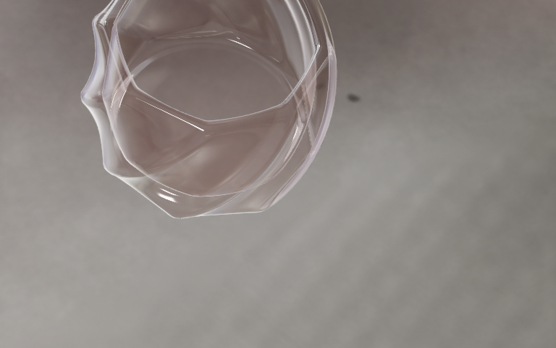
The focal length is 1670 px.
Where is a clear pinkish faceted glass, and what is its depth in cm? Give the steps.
Location: (259, 108)
Edge pixels: (88, 109), (333, 109)
Span in the image = 333 - 88 = 245 px
True span ≈ 6.6 cm
Distance = focal length · true span / span in the image = 1670 · 6.6 / 245 = 45.0 cm
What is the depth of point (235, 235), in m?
0.470
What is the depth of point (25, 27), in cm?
49.7
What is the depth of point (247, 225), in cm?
47.2
